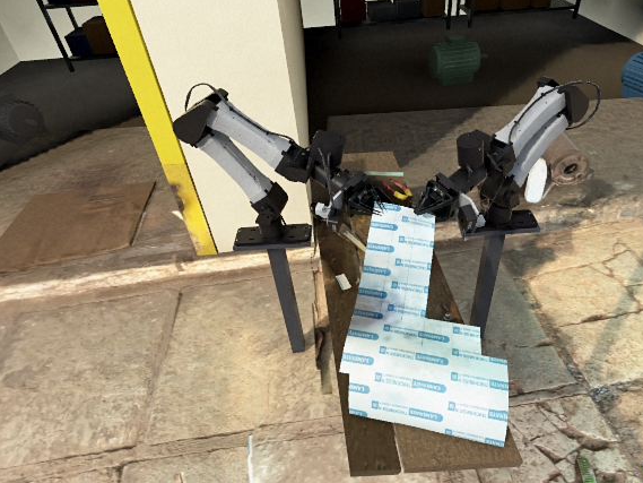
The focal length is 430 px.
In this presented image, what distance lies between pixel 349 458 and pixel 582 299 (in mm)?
1218

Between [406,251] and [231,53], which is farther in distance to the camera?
[231,53]

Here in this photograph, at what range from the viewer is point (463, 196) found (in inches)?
35.78

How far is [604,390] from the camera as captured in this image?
1.265 meters

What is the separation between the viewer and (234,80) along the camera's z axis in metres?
1.392

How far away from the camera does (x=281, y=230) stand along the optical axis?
1.180 metres

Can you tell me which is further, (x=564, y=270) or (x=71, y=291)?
(x=71, y=291)

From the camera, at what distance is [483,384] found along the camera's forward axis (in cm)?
74.0

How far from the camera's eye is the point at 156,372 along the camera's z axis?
1565 millimetres

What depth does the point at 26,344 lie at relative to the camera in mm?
1761

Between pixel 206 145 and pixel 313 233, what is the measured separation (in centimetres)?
88.8

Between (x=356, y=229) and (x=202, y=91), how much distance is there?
0.686 metres

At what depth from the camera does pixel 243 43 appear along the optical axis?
51.92 inches

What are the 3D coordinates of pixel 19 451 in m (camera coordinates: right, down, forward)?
(-0.923, 0.646, 1.439)

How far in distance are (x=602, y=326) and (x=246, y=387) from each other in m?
1.231

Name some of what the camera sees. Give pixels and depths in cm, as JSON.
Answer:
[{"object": "flat brown sheet", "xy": [121, 209], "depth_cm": 217.9}, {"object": "white plastic bottle", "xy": [536, 195], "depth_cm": 175.2}]

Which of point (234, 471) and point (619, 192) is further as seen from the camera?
point (619, 192)

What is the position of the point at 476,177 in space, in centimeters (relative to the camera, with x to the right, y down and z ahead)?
(34.9, -14.5, 94.1)
